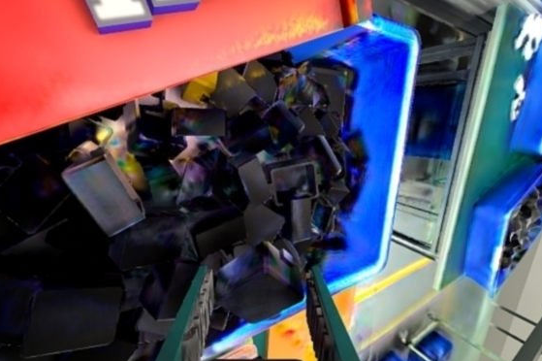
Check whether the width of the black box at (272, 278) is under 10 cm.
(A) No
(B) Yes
B
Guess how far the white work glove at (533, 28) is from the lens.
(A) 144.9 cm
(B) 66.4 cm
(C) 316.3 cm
B
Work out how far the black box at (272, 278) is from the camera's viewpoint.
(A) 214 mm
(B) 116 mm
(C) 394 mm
B
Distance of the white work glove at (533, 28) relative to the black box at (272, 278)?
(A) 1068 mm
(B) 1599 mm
A
